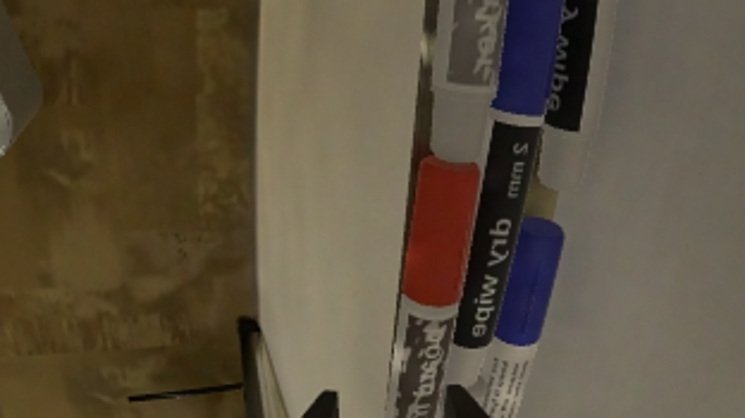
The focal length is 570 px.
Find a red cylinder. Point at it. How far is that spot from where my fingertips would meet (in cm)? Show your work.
Where the fingertips would meet: at (390, 411), depth ≈ 10.9 cm
Red cylinder: at (433, 216), depth ≈ 15.3 cm
Forward = object depth − fingertip depth = 15.3 − 10.9 = 4.4 cm
Right of the fingertips ≈ 1.2 cm
Down from the fingertips ≈ -3.7 cm
Distance = √(forward² + right² + down²) = √(4.4² + 1.2² + (-3.7)²) = 5.9 cm
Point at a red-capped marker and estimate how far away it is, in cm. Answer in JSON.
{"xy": [431, 352], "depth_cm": 16.7}
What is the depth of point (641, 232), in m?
0.153
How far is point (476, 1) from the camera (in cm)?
13.4
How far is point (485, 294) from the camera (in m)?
0.169
